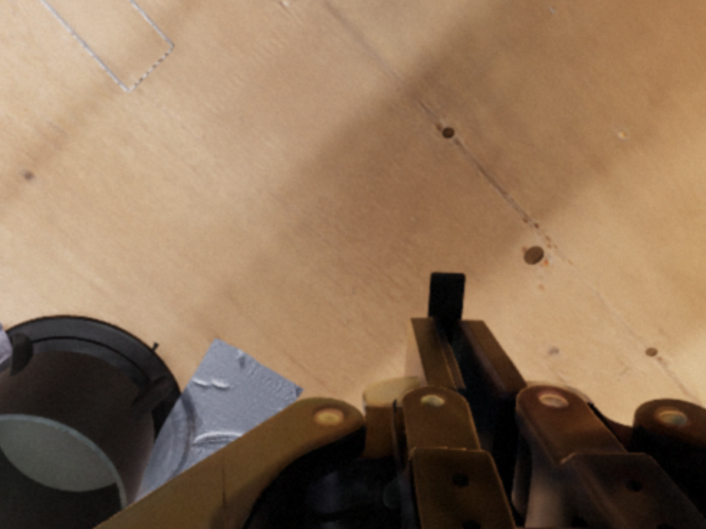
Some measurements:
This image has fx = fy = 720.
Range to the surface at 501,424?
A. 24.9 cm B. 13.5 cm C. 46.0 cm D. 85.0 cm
B.

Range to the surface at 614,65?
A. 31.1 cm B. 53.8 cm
A.

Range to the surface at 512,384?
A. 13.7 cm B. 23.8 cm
A.

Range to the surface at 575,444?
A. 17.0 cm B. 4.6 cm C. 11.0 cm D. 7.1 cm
C.

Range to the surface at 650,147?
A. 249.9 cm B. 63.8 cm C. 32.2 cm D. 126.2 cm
C.

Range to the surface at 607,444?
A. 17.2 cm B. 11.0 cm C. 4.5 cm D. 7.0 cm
B.

